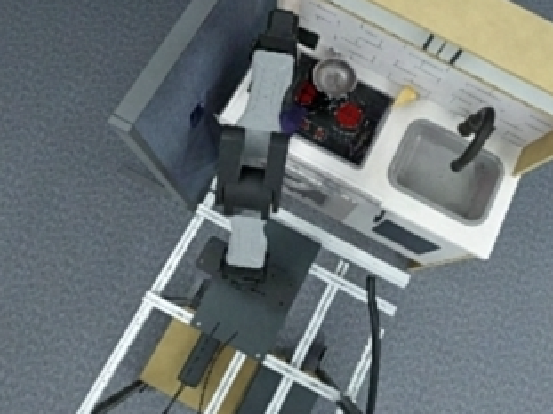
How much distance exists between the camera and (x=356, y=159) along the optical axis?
3.833ft

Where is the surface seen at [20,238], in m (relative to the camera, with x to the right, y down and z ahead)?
(-0.763, 0.080, 1.782)

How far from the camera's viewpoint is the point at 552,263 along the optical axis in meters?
1.779

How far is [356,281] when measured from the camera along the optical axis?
5.796 ft

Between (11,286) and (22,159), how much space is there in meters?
0.394

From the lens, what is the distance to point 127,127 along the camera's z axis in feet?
3.212

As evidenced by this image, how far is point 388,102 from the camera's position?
119.0 centimetres

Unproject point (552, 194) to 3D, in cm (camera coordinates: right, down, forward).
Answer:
(99.1, -4.7, 181.8)

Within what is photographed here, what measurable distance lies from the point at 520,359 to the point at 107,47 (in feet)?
5.682

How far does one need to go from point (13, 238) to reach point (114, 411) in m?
0.600

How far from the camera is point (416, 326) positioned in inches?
68.73

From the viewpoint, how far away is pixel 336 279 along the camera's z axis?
113.4 centimetres

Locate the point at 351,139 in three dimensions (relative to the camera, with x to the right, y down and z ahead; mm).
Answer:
(173, -155, 1175)

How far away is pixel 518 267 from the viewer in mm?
1777

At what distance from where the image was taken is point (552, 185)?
5.981 feet

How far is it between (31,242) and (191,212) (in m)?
0.480

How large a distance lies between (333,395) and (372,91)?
644 mm
